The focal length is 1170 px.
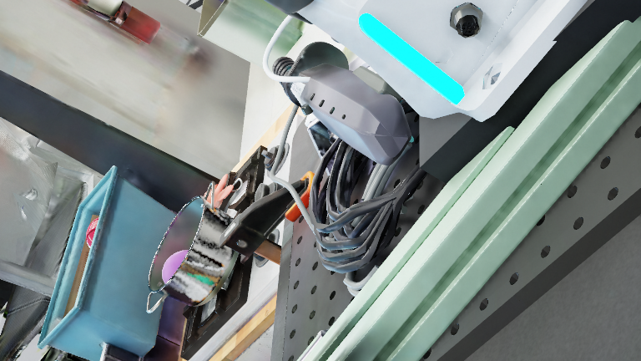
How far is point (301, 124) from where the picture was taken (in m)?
1.11

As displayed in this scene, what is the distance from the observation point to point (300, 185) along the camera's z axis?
37.79 inches

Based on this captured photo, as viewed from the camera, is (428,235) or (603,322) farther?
(428,235)

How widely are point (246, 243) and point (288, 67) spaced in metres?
0.16

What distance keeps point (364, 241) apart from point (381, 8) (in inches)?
7.56

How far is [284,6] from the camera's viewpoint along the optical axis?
0.65 m

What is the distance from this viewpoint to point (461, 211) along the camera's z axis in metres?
0.64

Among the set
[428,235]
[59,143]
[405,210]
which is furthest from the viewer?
[59,143]

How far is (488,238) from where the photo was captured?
657 mm

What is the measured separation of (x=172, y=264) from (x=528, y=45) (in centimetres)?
85.7

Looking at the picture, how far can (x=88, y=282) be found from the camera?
4.740ft

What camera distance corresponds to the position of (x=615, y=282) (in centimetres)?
58.2

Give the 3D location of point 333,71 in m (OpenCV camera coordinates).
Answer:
(0.009, -0.080, 0.855)

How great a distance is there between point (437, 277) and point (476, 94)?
0.343 ft

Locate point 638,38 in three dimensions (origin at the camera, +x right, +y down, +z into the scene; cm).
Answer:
(16.2, -7.2, 59.7)

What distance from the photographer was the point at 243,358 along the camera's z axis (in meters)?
1.38

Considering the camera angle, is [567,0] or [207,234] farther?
[207,234]
